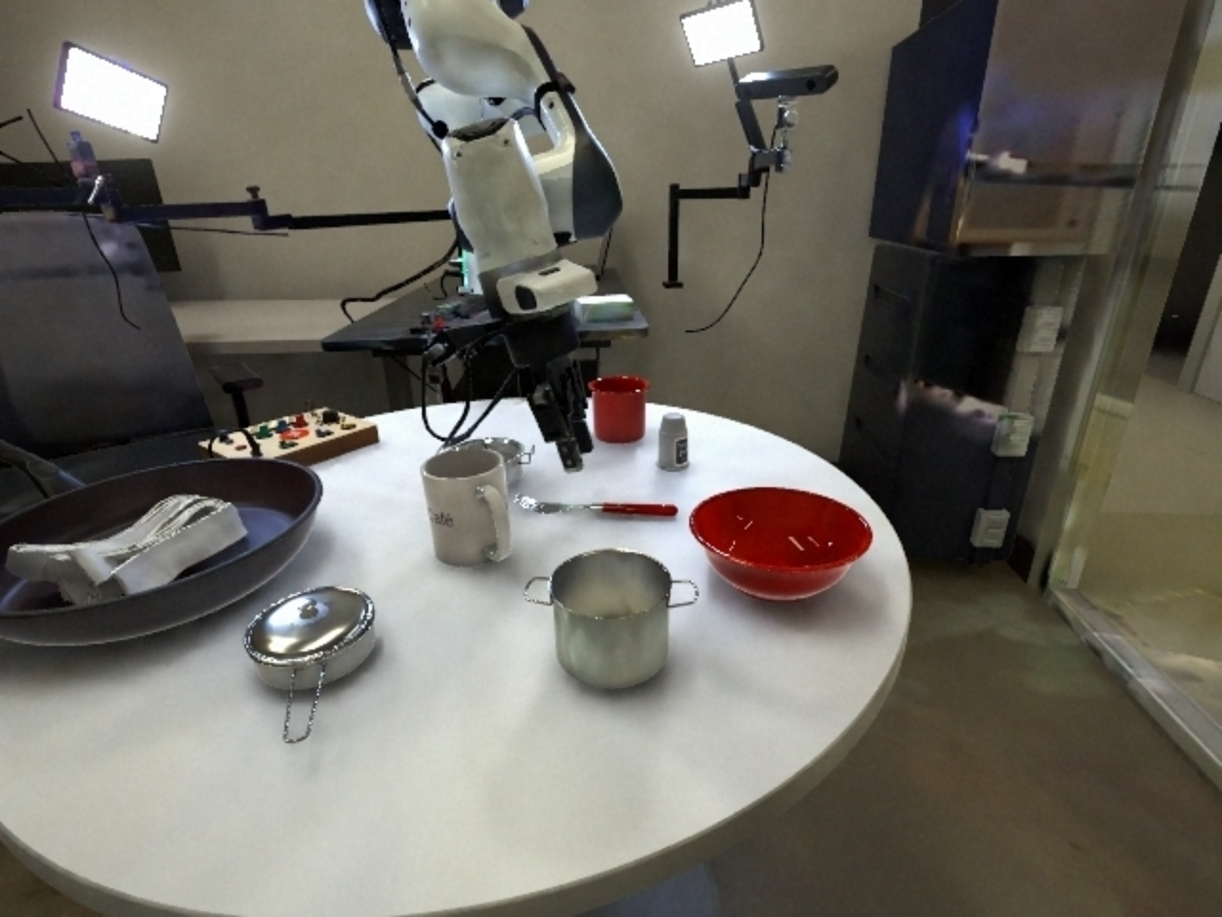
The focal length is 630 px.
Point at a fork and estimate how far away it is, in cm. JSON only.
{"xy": [596, 507], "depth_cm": 73.0}
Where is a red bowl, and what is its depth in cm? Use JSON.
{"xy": [758, 549], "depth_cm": 63.9}
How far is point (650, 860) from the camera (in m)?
0.352
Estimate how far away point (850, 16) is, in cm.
190.5
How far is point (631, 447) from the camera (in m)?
0.921
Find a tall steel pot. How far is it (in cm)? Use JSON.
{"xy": [625, 631], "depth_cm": 44.9}
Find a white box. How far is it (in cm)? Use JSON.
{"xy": [596, 306], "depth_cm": 121.1}
